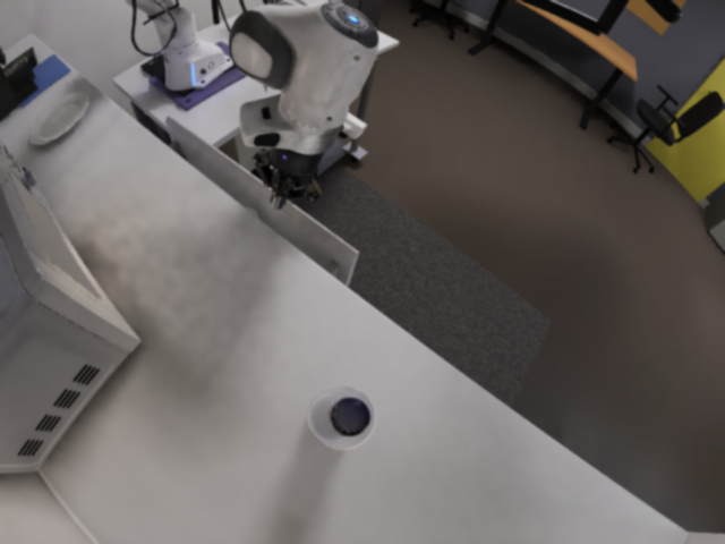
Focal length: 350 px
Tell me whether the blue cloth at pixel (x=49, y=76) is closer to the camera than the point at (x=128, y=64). yes
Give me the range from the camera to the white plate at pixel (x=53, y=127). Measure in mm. about 563 mm
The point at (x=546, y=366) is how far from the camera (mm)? about 1482 mm
